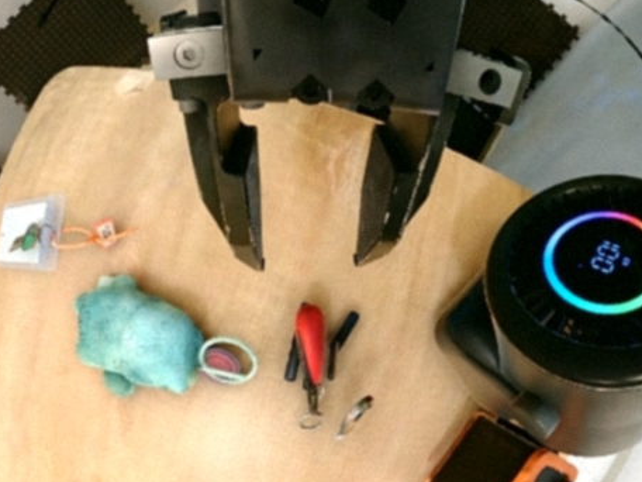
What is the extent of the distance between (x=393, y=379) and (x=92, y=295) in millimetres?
228

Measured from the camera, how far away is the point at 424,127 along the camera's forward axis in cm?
7.1

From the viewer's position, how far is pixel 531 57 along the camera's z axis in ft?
2.909

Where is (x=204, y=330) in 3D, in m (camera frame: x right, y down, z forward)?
(-0.083, 0.064, 0.209)

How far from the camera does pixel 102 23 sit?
79.4 cm

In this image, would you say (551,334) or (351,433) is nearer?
(551,334)

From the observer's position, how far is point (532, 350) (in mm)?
106

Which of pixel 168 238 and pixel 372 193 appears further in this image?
pixel 168 238

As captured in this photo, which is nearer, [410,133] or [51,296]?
[410,133]

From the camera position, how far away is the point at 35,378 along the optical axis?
0.595 feet

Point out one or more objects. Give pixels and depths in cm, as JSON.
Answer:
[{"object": "dark grey cylinder", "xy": [611, 337], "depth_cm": 8.6}, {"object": "teal plush keychain", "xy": [142, 338], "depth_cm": 16.8}]

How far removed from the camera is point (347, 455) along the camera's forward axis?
202 millimetres

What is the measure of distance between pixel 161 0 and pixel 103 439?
1.661 meters

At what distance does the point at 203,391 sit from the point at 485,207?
0.271 meters

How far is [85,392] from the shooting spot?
0.187m

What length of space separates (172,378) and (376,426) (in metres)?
0.153

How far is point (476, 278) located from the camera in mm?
218

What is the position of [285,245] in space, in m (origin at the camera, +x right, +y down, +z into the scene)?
(-0.026, 0.004, 0.226)
